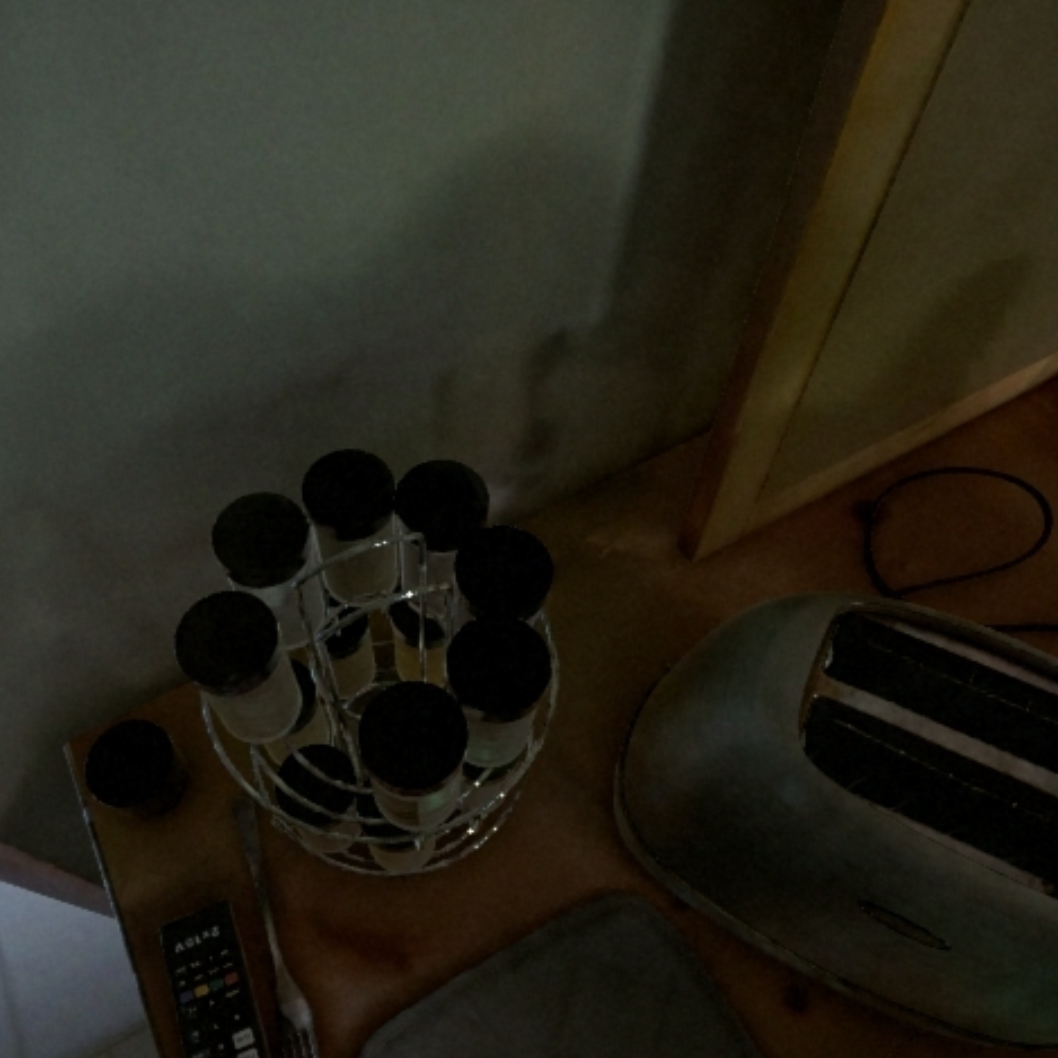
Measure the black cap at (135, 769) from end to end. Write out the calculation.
Physical size ≈ 6.7 cm
Edge pixels: (101, 735), (173, 807)
Size in the image = √((173 − 101)² + (807 − 735)²) = 102 px
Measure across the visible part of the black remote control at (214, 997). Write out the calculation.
Physical size ≈ 4.3 cm
Edge pixels: (176, 1007), (252, 988)
Size in the image = √((252 − 176)² + (1007 − 988)²) = 78 px
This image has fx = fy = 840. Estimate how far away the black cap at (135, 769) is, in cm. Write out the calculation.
Distance from the camera = focal length × physical size ÷ size in the image = 840 × 6.7 ÷ 102 = 55.2 cm
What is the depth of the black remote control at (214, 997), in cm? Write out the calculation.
Distance from the camera = focal length × physical size ÷ size in the image = 840 × 4.3 ÷ 78 = 46.3 cm
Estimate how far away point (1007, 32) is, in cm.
35.9
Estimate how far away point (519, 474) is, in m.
0.652
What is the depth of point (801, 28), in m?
0.426
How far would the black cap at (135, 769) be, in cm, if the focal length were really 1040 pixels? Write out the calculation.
Distance from the camera = focal length × physical size ÷ size in the image = 1040 × 6.7 ÷ 102 = 68.3 cm
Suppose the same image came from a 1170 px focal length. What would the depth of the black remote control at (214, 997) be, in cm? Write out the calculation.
Distance from the camera = focal length × physical size ÷ size in the image = 1170 × 4.3 ÷ 78 = 64.5 cm
